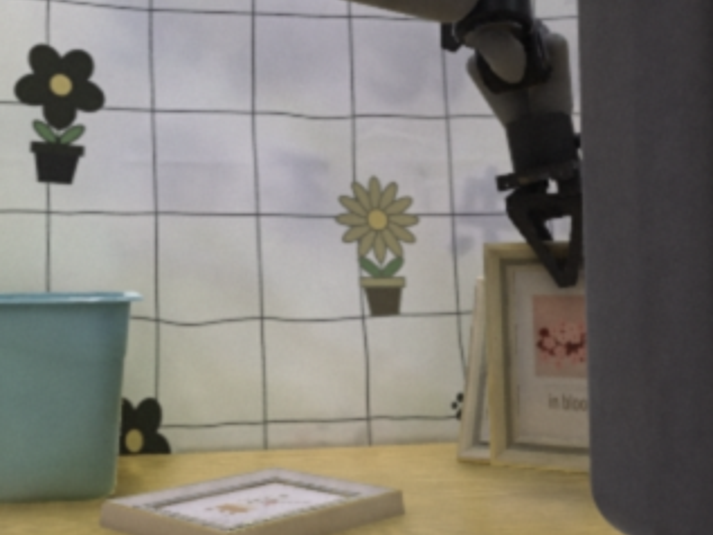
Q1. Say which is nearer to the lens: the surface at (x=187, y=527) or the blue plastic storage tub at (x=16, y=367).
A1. The closer one is the surface at (x=187, y=527).

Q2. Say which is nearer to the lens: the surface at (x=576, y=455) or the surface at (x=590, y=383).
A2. The closer one is the surface at (x=590, y=383).

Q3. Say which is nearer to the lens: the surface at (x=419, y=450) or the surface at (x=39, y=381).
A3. The closer one is the surface at (x=39, y=381).

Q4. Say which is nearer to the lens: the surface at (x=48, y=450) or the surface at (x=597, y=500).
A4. The closer one is the surface at (x=597, y=500).

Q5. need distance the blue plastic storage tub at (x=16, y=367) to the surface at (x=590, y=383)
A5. 22.1 in or so.

